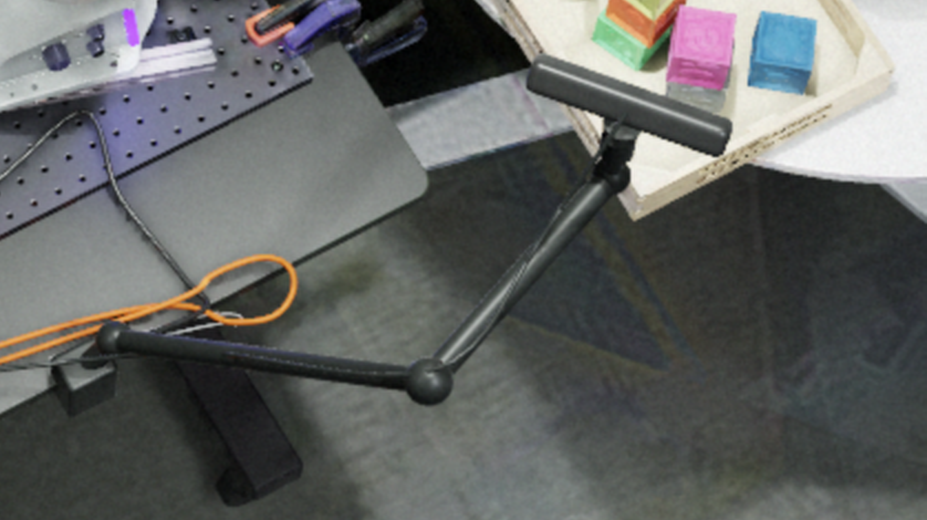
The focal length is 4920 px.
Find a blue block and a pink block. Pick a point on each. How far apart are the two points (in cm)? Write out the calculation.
Blue block: pixel (786, 60), depth ≈ 457.8 cm
Pink block: pixel (693, 27), depth ≈ 452.8 cm
Offset in the image plane ≈ 9.6 cm
Depth offset = 457.8 - 452.8 = 5.0 cm
Straight-line distance = √(offset in the image plane² + depth offset²) = √(9.6² + 5.0²) = 10.8 cm
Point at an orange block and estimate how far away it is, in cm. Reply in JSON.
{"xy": [625, 9], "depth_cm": 455.8}
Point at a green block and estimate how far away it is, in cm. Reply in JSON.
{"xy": [618, 38], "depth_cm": 460.3}
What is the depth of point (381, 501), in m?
5.227
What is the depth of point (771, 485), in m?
5.259
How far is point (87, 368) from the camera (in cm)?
441.6
